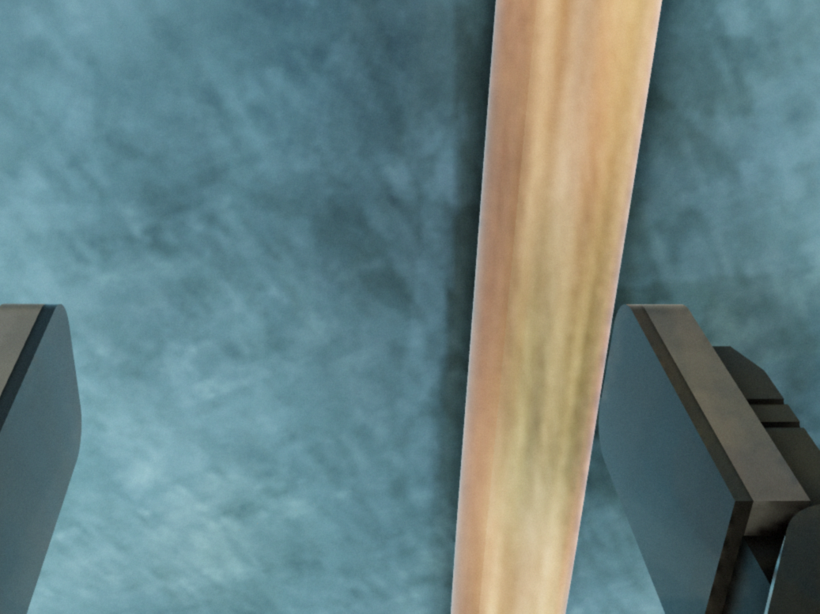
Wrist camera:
<question>Work out how far the gripper fingertips are from the stick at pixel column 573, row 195. Use m.</question>
<answer>The stick is 0.058m away.</answer>
<question>Which one is the hand closer to, pixel column 496, row 491 or pixel column 181, row 457?</question>
<answer>It's pixel column 496, row 491 that's closer.</answer>
<question>Is the gripper pointing at pixel column 209, row 239 tightly enough, meaning within 0.01m?</question>
<answer>nope</answer>
